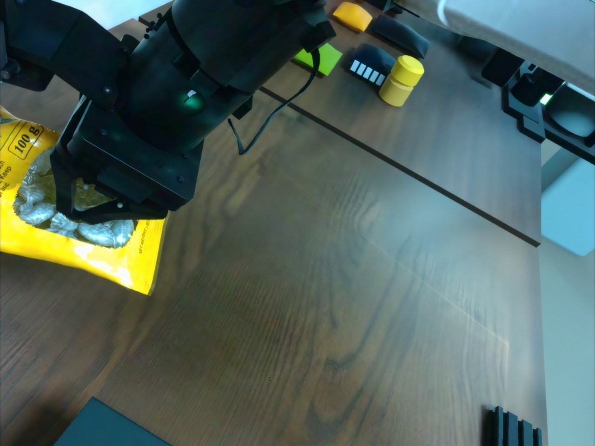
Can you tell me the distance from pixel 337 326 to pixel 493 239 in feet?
1.263

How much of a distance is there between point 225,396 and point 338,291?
20.3 centimetres

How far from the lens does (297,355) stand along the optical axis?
519mm

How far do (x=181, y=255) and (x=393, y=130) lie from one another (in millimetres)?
527

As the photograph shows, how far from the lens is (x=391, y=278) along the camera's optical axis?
2.135 feet

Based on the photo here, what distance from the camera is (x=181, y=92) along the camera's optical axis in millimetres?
228

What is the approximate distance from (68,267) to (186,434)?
0.679 feet

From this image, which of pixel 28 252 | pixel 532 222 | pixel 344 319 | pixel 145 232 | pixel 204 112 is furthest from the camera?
pixel 532 222

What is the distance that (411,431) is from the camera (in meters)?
0.510

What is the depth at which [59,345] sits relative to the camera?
0.434 metres

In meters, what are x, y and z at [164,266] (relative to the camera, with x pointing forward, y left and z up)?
(0.530, 0.149, -0.049)

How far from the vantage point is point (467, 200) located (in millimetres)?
845

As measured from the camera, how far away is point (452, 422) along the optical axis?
537 millimetres

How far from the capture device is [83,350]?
43.9 centimetres

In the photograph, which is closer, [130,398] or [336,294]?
[130,398]

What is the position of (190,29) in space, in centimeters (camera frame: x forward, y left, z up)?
(21.3, 4.8, 8.7)

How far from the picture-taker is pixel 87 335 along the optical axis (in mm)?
449

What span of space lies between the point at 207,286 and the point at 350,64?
24.90 inches

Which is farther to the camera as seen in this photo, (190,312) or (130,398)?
(190,312)

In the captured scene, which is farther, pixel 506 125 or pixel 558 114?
pixel 558 114

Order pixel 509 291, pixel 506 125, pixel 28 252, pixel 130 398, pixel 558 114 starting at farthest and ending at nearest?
pixel 558 114
pixel 506 125
pixel 509 291
pixel 130 398
pixel 28 252

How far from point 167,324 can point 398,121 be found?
643 millimetres

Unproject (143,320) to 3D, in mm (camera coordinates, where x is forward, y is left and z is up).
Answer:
(480, 156, -99)
